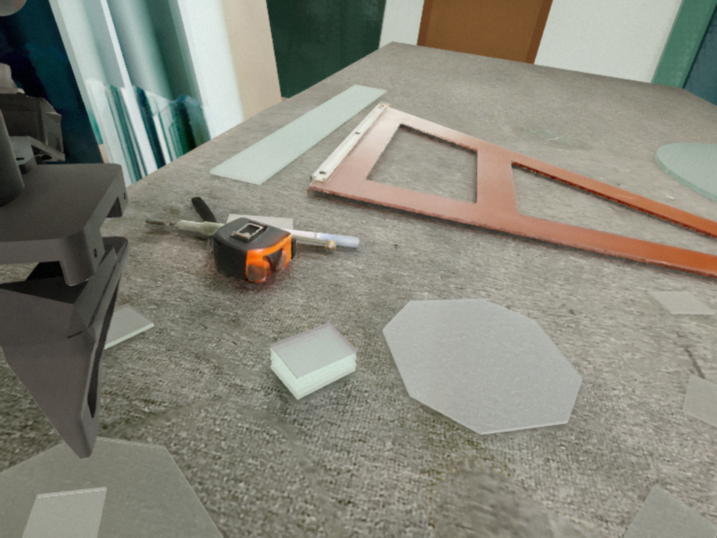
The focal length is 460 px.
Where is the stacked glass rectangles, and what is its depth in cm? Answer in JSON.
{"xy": [328, 343], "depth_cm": 33.6}
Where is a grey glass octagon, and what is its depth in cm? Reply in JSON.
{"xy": [458, 358], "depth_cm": 36.3}
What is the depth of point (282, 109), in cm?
91.6
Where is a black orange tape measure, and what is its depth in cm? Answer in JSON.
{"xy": [242, 247], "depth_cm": 40.1}
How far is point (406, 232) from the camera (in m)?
0.54
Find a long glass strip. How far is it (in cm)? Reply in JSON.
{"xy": [260, 161], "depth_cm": 65.7}
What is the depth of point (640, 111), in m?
1.36
